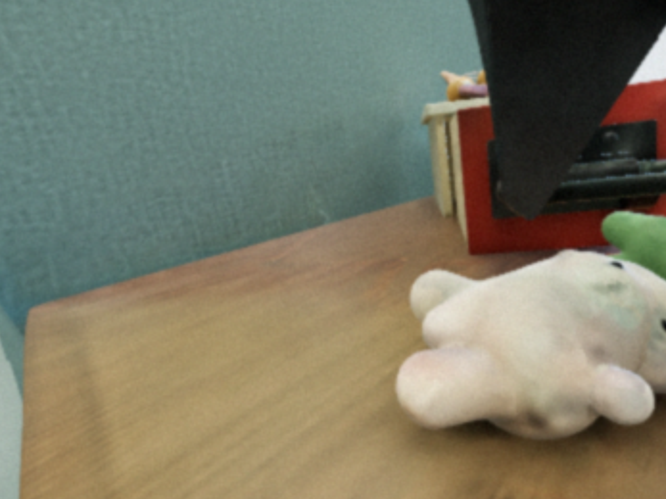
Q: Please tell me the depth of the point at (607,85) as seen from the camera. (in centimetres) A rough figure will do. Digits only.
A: 10
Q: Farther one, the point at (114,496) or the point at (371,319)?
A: point at (371,319)
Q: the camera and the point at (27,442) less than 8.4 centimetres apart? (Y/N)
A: N
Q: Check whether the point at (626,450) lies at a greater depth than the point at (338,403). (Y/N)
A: N
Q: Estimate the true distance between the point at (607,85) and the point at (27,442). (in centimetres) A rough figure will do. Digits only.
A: 20
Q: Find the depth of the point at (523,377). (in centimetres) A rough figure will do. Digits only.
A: 7
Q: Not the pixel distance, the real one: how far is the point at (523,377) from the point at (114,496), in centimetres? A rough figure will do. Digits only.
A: 9
